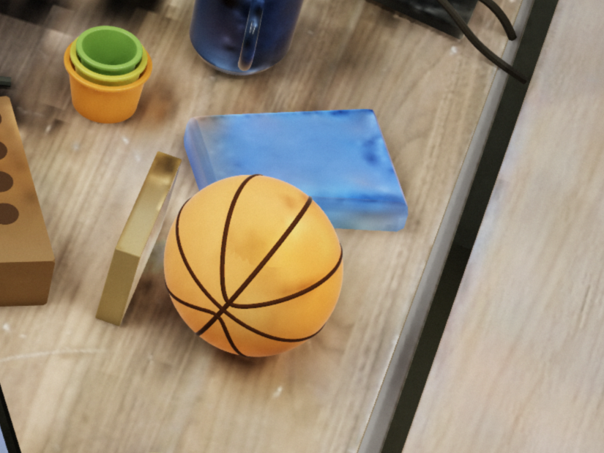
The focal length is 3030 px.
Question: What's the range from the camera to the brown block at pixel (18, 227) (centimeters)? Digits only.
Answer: 197

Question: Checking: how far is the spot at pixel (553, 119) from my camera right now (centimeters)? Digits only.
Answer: 212

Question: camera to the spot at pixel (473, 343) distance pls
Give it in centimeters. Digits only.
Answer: 197

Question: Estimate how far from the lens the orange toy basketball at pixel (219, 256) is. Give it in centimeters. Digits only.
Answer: 191

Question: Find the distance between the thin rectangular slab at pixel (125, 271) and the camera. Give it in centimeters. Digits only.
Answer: 195

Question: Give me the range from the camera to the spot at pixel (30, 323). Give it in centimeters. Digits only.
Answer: 198

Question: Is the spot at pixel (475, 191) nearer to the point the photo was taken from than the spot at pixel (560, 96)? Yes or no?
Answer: No

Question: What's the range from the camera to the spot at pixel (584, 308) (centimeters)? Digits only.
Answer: 200

